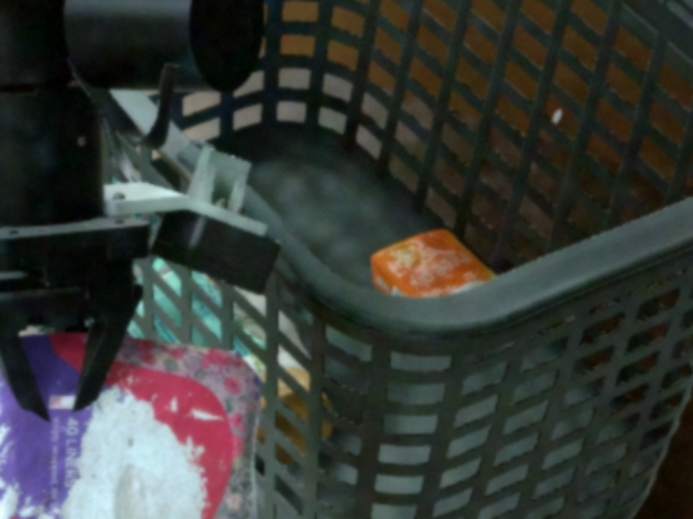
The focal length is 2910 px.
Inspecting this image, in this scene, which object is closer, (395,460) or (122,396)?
(122,396)

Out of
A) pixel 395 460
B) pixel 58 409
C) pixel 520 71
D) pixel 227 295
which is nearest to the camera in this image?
pixel 58 409

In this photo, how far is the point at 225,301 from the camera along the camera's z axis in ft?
4.575

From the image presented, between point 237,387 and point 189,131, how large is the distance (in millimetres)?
593

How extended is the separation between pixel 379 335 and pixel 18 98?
208 millimetres

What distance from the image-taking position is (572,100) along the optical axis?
1556 millimetres

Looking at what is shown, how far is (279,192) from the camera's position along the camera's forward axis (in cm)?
171.8

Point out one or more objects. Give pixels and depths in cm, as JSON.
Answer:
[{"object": "grey plastic basket", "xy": [474, 442], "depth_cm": 157.4}]

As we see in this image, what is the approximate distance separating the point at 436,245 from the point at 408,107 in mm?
203

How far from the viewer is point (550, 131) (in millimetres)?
1578

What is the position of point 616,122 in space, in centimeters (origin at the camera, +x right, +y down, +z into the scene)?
(16.6, -8.4, 179.8)

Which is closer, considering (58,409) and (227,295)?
(58,409)

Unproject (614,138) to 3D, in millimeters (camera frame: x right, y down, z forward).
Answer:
(141, -64, 1536)

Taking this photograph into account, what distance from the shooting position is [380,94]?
169.4cm

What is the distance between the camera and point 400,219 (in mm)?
1704

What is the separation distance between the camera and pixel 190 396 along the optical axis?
121.3 centimetres

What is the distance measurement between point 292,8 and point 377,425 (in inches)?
21.71

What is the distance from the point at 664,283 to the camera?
138.0cm
